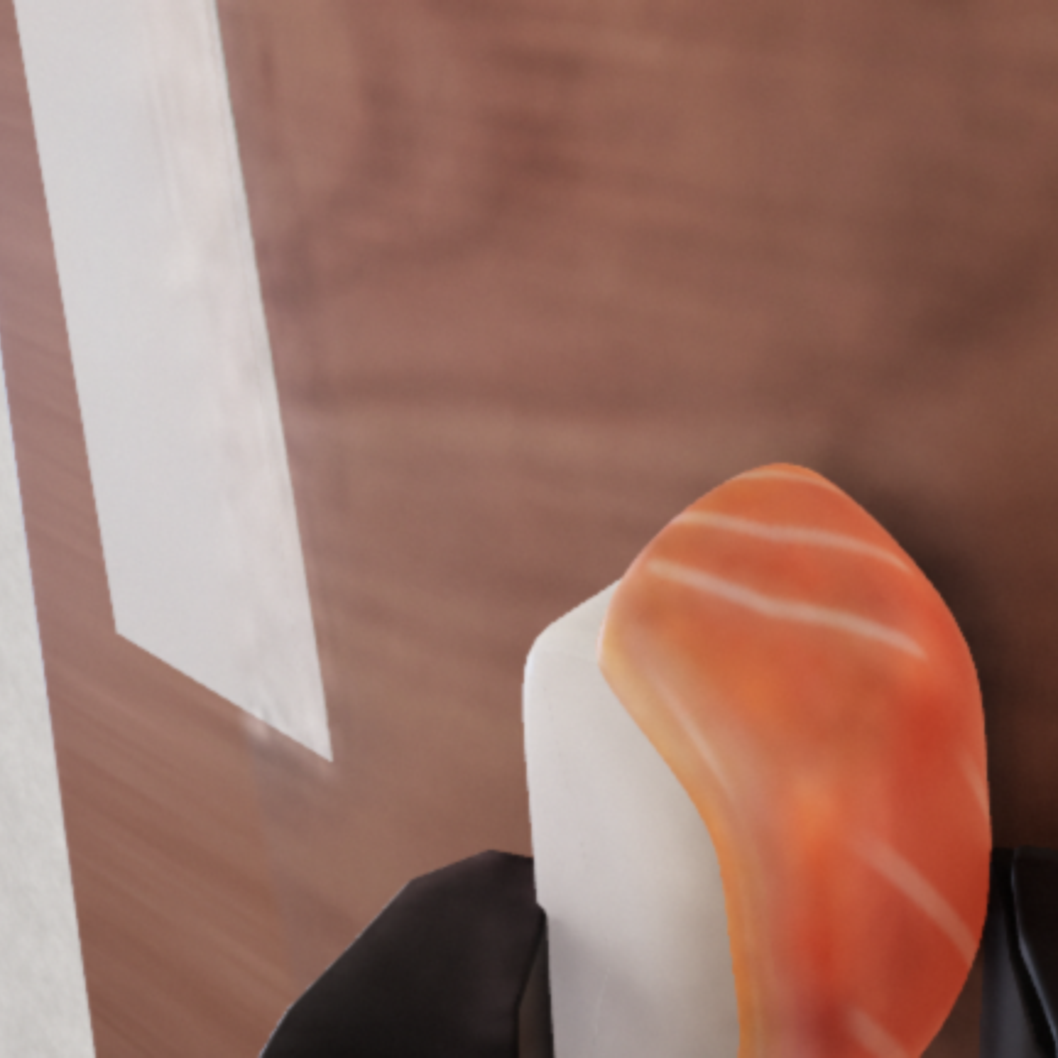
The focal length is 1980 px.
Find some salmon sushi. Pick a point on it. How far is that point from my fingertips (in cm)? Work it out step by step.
Where the fingertips would meet: pixel (769, 992), depth ≈ 15.6 cm
Salmon sushi: pixel (792, 735), depth ≈ 13.1 cm
Ahead = object depth - fingertip depth = 13.1 - 15.6 = -2.5 cm
Right of the fingertips ≈ 0.1 cm
Down from the fingertips ≈ -2.3 cm
Straight-line distance = √(ahead² + right² + down²) = √((-2.5)² + 0.1² + (-2.3)²) = 3.4 cm
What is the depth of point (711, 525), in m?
0.136
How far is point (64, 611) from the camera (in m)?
0.257
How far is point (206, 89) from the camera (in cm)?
20.4
